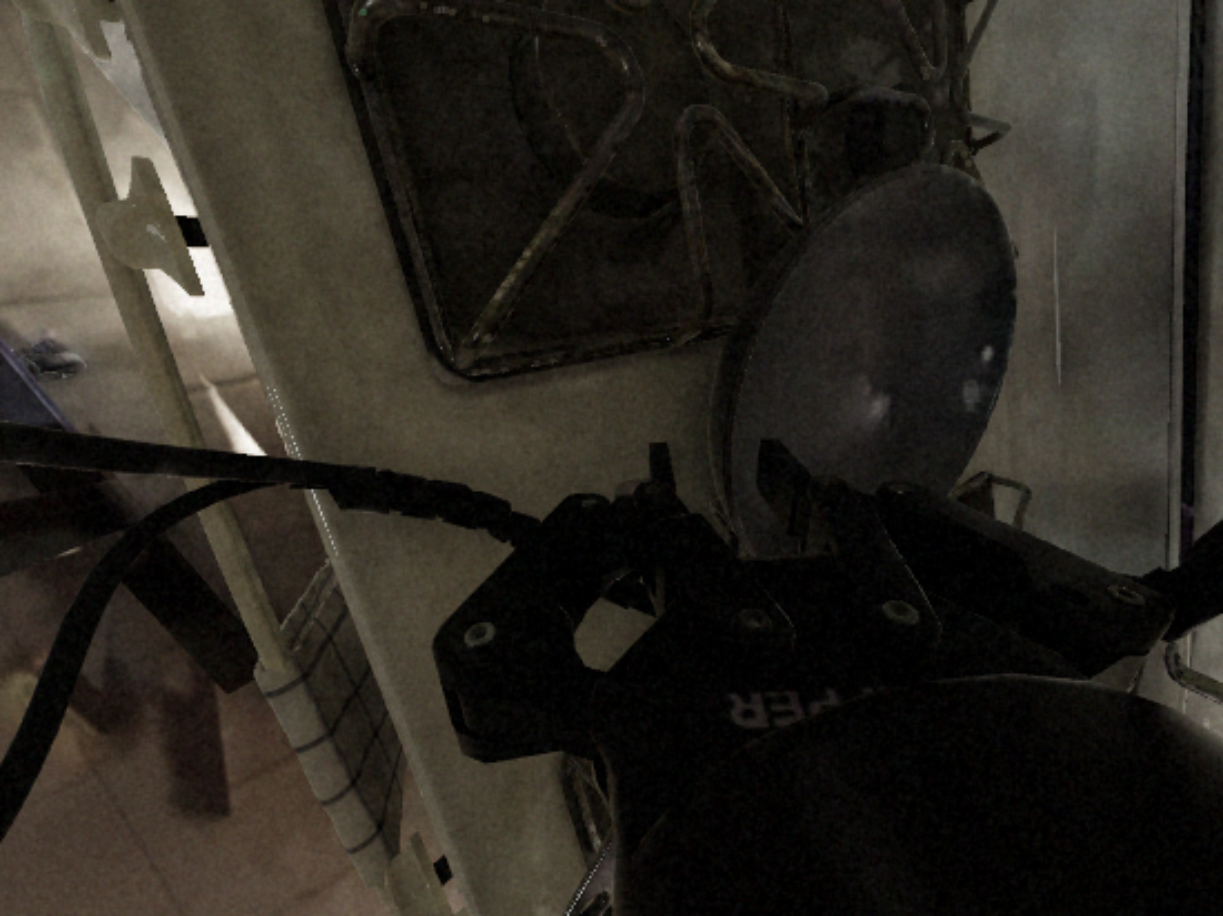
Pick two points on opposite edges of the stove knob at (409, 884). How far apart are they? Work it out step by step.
Physical size: about 3.3 cm
Opposite edges: (384, 887), (446, 881)
Size in pixels = sqrt((446 - 384)^2 + (887 - 881)^2) = 62 px
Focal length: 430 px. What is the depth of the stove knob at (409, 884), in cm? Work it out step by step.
Depth = focal length * physical size / size in pixels = 430 * 3.3 / 62 = 22.9 cm
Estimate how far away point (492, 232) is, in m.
0.193
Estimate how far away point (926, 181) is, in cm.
18.0
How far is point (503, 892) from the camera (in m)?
0.180
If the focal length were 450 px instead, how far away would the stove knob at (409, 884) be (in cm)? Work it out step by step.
Depth = focal length * physical size / size in pixels = 450 * 3.3 / 62 = 24.0 cm
